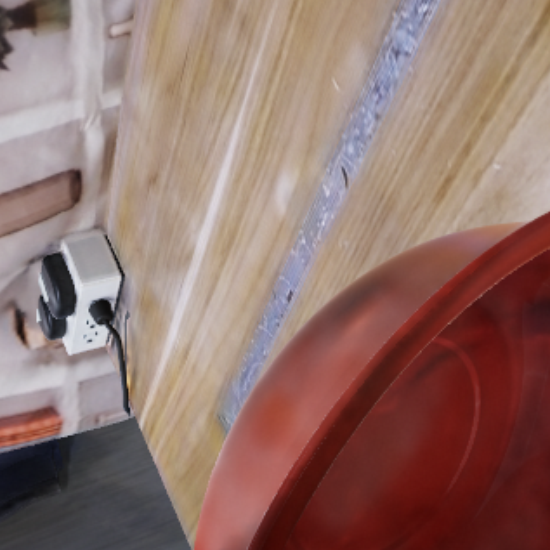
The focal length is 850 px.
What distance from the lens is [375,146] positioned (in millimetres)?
434

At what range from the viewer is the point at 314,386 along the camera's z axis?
14.5cm

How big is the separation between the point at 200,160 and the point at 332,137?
0.575 feet

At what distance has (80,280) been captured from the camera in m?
0.81

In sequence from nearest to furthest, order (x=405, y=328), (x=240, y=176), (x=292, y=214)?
1. (x=405, y=328)
2. (x=292, y=214)
3. (x=240, y=176)

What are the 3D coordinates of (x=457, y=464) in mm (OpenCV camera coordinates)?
(48, 50, 235)

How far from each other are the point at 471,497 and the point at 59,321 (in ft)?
2.26

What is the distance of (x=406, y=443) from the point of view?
0.717 ft

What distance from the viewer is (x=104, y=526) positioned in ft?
6.65

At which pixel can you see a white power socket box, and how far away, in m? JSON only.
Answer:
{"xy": [85, 276], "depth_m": 0.815}

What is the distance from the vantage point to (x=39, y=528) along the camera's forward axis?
1981 millimetres

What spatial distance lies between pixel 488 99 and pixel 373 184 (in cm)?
9.5

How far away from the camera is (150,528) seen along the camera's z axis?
2.05 m

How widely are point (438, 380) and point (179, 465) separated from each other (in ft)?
2.10

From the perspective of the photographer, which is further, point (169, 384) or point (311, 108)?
point (169, 384)

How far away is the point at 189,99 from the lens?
23.96 inches

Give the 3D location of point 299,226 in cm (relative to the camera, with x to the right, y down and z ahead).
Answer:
(1.4, -3.0, 51.9)

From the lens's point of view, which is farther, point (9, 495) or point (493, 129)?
point (9, 495)
